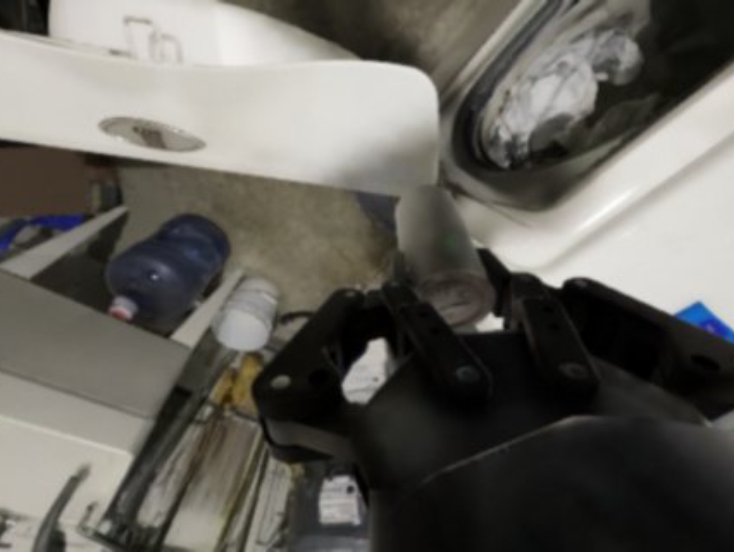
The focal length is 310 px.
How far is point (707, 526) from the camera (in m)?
0.029
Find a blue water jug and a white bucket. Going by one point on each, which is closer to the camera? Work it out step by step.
Blue water jug: pixel (173, 287), depth ≈ 99.0 cm
White bucket: pixel (261, 297), depth ≈ 133.9 cm
Comparison: 99.0 < 133.9
Closer: blue water jug
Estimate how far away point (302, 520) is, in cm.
98.0
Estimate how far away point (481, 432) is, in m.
0.067
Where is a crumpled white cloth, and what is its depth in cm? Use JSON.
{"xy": [603, 57], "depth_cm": 60.0}
